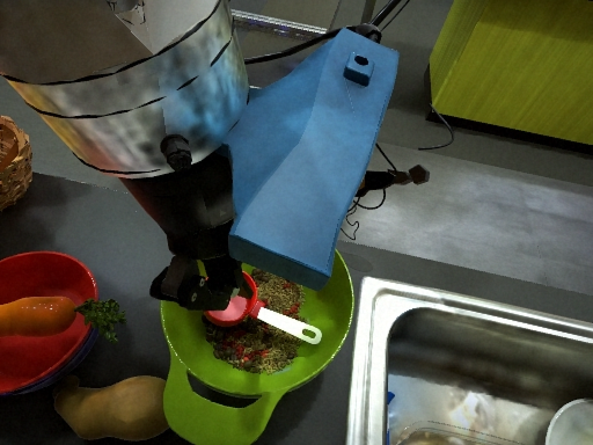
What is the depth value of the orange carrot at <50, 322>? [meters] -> 0.313 m
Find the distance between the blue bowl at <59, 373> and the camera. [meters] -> 0.330 m
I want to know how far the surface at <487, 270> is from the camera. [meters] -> 1.504 m
